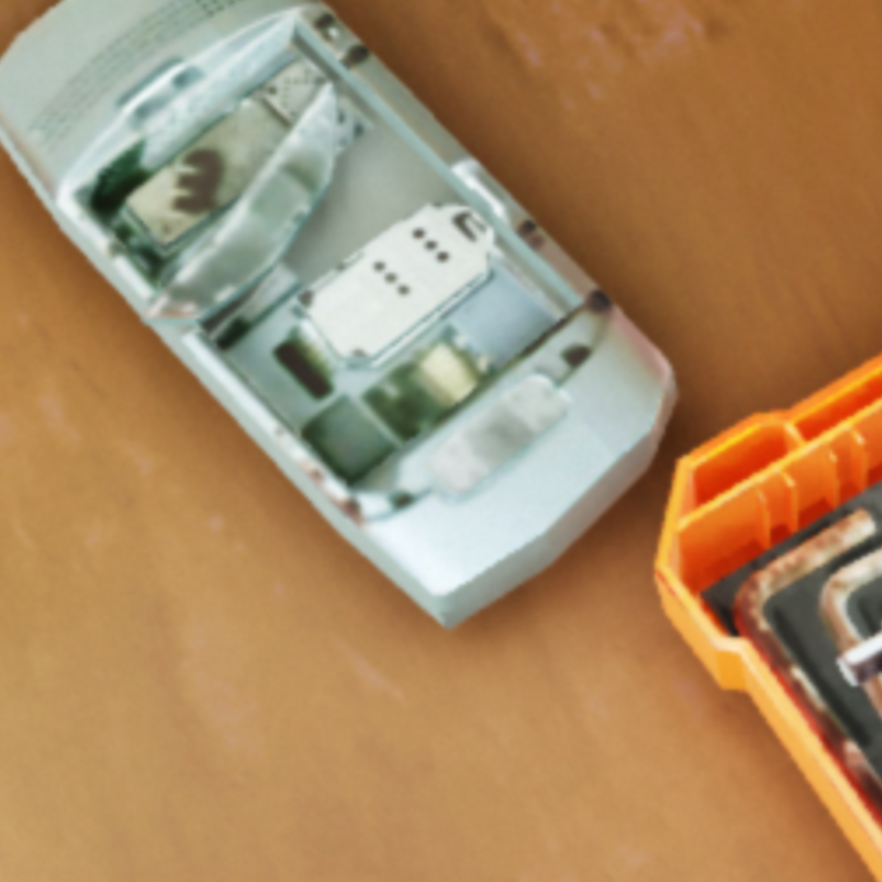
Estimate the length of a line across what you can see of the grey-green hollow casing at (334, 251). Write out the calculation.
True size ≈ 4.9 cm
Opposite edges: (199, 379), (454, 138)
Size in pixels = √((454 − 199)² + (379 − 138)²) = 351 px
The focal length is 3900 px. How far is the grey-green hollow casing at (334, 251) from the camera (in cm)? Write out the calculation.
Depth = focal length × true size / size in pixels = 3900 × 4.9 / 351 = 54.4 cm
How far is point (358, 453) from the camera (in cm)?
52.8
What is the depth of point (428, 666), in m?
0.52
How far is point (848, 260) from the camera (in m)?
0.54
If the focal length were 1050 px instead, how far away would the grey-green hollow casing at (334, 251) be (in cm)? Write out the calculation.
Depth = focal length × true size / size in pixels = 1050 × 4.9 / 351 = 14.7 cm
